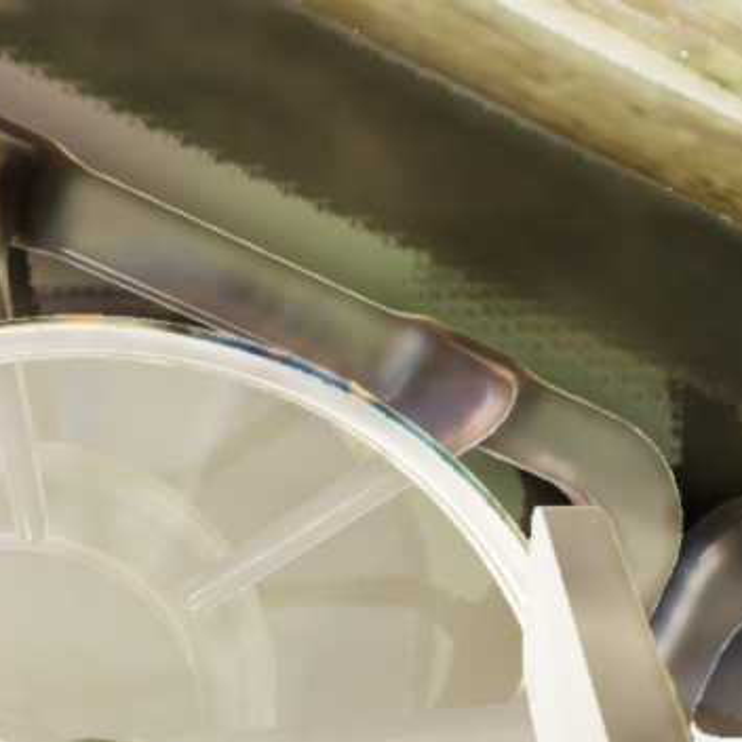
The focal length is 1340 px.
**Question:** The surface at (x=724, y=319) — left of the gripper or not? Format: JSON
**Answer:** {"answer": false}

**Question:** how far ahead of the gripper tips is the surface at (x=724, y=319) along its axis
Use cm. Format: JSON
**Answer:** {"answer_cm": 16.6}

